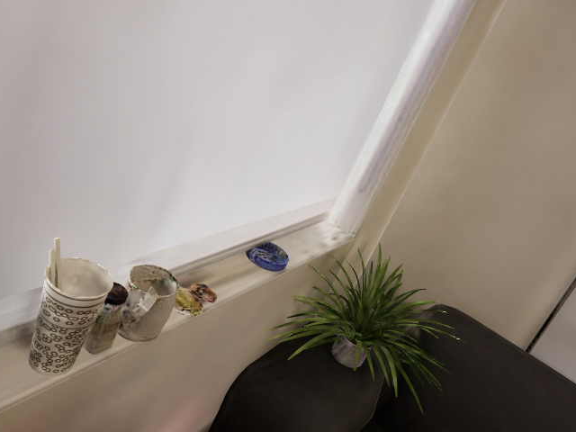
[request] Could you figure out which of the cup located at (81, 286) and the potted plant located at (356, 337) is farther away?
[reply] I'd go with the potted plant.
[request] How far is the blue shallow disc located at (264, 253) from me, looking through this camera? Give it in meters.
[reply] The depth is 1.42 m.
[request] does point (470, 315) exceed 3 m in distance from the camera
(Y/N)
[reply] N
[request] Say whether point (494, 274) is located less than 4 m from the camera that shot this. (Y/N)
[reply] Y
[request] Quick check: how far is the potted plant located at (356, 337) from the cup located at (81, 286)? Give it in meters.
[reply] Approximately 0.91 m.
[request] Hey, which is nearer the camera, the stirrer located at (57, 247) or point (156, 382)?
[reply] Pretty sure it's the stirrer located at (57, 247).
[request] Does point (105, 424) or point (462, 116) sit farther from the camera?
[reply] It would be point (462, 116).
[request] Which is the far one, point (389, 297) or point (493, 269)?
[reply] Point (493, 269) is the farther one.
